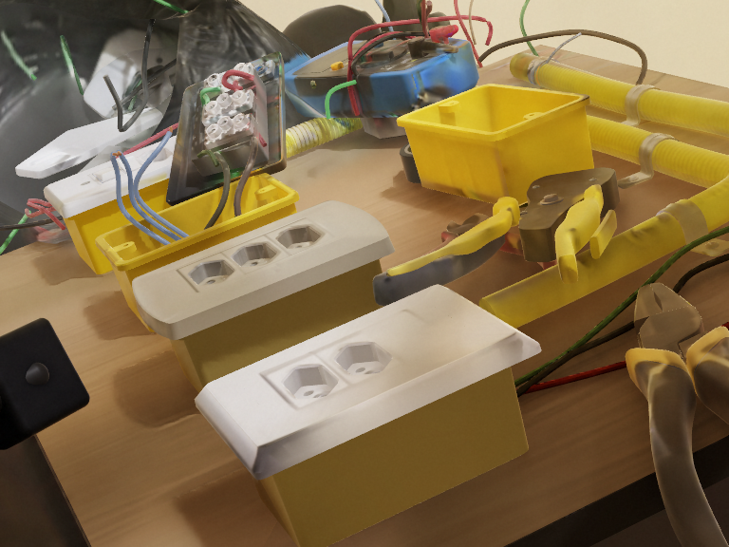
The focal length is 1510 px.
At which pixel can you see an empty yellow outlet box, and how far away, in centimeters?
(448, 139), 85.3 centimeters

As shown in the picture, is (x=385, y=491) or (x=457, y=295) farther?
(x=457, y=295)

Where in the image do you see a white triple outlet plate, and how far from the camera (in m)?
(165, 303), 0.700 m

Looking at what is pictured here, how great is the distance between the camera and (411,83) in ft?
3.21

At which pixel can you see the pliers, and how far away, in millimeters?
[683,371], 578 millimeters

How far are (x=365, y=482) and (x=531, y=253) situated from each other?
204mm

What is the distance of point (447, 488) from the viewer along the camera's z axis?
57.8 centimetres

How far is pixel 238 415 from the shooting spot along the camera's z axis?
0.57m

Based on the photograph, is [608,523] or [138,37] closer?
[608,523]

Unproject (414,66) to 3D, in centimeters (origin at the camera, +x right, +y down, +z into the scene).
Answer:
(3.3, -13.5, 98.6)

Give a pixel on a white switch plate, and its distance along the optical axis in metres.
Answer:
(78,191), 0.938 metres

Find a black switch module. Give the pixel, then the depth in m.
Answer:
(251, 130), 0.881 m

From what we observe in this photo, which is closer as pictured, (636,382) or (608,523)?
(608,523)

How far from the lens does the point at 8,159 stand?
3.835 ft

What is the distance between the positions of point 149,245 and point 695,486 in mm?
446

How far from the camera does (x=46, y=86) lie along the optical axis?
3.798 ft

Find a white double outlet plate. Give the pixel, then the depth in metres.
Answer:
(301, 400), 0.563 metres

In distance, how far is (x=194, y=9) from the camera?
1096mm

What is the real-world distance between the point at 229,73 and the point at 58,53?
11.51 inches

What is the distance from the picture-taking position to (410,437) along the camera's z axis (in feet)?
1.85

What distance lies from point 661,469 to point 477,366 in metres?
0.08

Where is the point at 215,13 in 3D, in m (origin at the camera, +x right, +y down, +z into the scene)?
(-0.107, -0.187, 1.086)

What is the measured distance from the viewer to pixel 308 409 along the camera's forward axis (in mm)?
554
